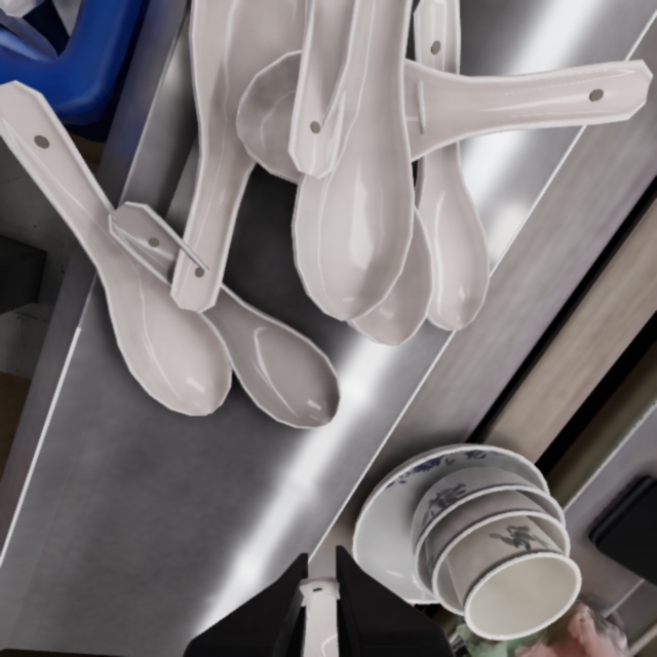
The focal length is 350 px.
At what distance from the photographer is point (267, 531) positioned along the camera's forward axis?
0.707 ft

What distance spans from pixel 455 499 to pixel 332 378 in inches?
4.85

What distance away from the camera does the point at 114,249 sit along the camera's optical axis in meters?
0.13

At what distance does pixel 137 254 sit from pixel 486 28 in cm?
16.2

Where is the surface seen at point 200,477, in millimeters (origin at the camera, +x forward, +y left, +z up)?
(190, 70, -82)

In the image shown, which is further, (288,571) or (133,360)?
(133,360)

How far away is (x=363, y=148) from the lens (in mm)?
118

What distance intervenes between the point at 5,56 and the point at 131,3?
49mm

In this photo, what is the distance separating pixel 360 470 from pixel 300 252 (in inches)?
5.96

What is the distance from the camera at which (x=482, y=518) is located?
0.21 m

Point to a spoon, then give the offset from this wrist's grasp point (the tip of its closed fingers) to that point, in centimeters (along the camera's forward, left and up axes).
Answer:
(452,93), offset (-2.5, -4.5, 17.9)

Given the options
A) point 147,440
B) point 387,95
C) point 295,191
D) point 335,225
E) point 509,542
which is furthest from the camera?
point 509,542

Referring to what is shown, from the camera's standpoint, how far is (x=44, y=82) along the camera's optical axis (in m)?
0.13

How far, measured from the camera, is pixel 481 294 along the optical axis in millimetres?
171

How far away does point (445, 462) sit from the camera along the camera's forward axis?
259 mm

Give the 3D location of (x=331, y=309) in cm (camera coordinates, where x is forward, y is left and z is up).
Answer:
(12.9, -0.1, 0.7)

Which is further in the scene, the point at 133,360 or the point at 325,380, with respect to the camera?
the point at 325,380

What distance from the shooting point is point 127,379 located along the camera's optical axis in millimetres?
161
